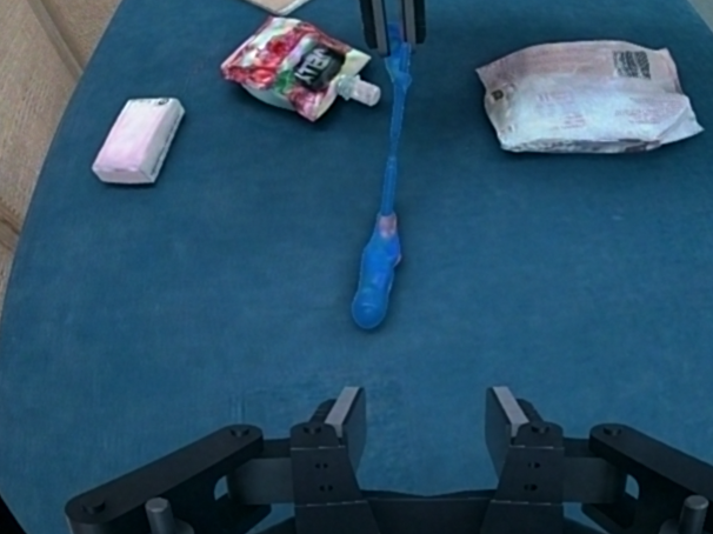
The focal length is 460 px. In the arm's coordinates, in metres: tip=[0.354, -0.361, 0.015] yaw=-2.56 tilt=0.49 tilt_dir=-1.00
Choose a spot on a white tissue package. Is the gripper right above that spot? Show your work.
White tissue package: pixel (626, 105)
Where the gripper would land: (423, 435)
Error right in the image ≈ 0.157 m
Error up in the image ≈ 0.222 m
Image right, in the arm's axes = (cos(yaw), sin(yaw)) = (cos(-2.56), sin(-2.56)) = (-0.836, -0.549)
Image up, in the arm's axes = (-sin(yaw), cos(yaw)) = (0.549, -0.836)
Move = error right * image right + error up * image up = 0.157 * (-0.836, -0.549) + 0.222 * (0.549, -0.836) = (-0.009, -0.272) m
Goal = tip + move = (0.354, -0.361) + (-0.009, -0.272) = (0.345, -0.633) m
Length of the move = sqrt((-0.009)^2 + (-0.272)^2) = 0.272 m
Lined up (within 0.02 m)? 0.272 >= 0.02, so no
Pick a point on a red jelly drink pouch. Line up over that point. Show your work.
Red jelly drink pouch: pixel (274, 71)
Where the gripper would land: (423, 435)
Error right in the image ≈ -0.115 m
Error up in the image ≈ 0.253 m
Image right, in the arm's axes = (cos(yaw), sin(yaw)) = (cos(-2.56), sin(-2.56)) = (-0.836, -0.549)
Image up, in the arm's axes = (-sin(yaw), cos(yaw)) = (0.549, -0.836)
Move = error right * image right + error up * image up = -0.115 * (-0.836, -0.549) + 0.253 * (0.549, -0.836) = (0.235, -0.148) m
Goal = tip + move = (0.354, -0.361) + (0.235, -0.148) = (0.589, -0.509) m
Length of the move = sqrt(0.235^2 + (-0.148)^2) = 0.278 m
Lined up to begin with (within 0.02 m)? 0.278 >= 0.02, so no
